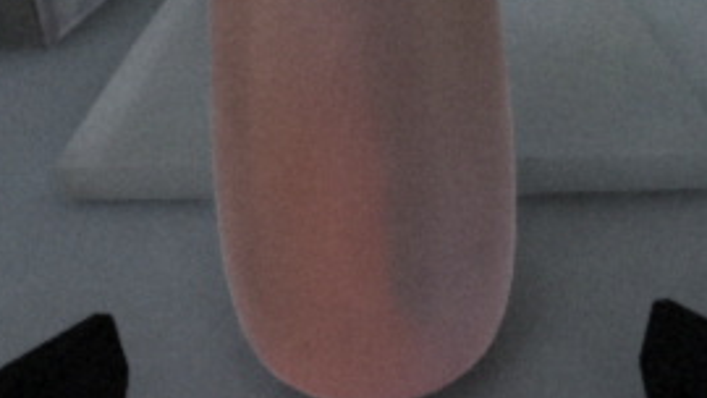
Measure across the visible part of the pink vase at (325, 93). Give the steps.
Real size ≈ 5.3 cm
Opposite edges: (209, 101), (507, 81)
Apparent size = sqrt((507 - 209)^2 + (101 - 81)^2) = 299 px
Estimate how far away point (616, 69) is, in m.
0.253
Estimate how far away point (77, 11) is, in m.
0.351
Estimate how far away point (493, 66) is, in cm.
12.3
